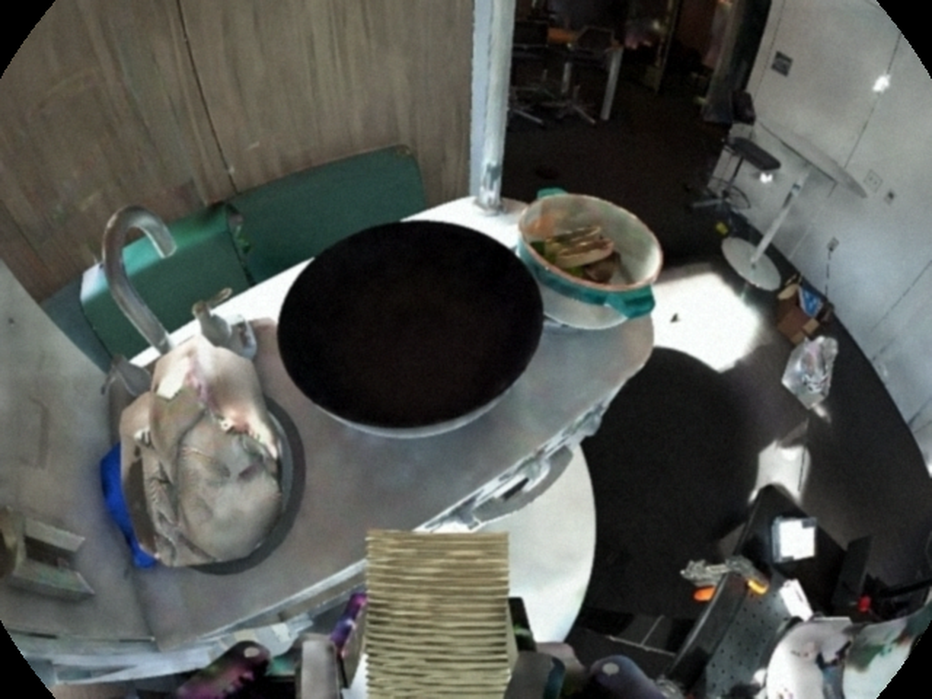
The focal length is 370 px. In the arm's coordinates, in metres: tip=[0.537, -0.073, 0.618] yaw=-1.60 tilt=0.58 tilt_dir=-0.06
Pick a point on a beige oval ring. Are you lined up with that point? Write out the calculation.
Beige oval ring: pixel (565, 258)
Where the gripper would land: (452, 582)
Gap right in the image ≈ 0.093 m
Gap up in the image ≈ 0.242 m
Image right, in the arm's axes = (cos(yaw), sin(yaw)) = (cos(-1.60), sin(-1.60)) = (-0.029, -1.000)
Image up, in the arm's axes = (-sin(yaw), cos(yaw)) = (1.000, -0.029)
Move = gap right × image right + gap up × image up = 0.093 × (-0.029, -1.000) + 0.242 × (1.000, -0.029) = (0.239, -0.100) m
Target = tip + move = (0.537, -0.073) + (0.239, -0.100) = (0.776, -0.173) m
Distance to move = √(0.239² + (-0.100)²) = 0.259 m
Lined up (within 0.02 m)? 0.259 ≥ 0.02, so no
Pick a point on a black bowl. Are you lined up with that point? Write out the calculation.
Black bowl: pixel (374, 360)
Where the gripper would land: (452, 582)
Gap right in the image ≈ -0.057 m
Gap up in the image ≈ 0.165 m
Image right, in the arm's axes = (cos(yaw), sin(yaw)) = (cos(-1.60), sin(-1.60)) = (-0.029, -1.000)
Image up, in the arm's axes = (-sin(yaw), cos(yaw)) = (1.000, -0.029)
Move = gap right × image right + gap up × image up = -0.057 × (-0.029, -1.000) + 0.165 × (1.000, -0.029) = (0.167, 0.052) m
Target = tip + move = (0.537, -0.073) + (0.167, 0.052) = (0.704, -0.021) m
Distance to move = √(0.167² + 0.052²) = 0.175 m
Lined up (within 0.02 m)? 0.175 ≥ 0.02, so no
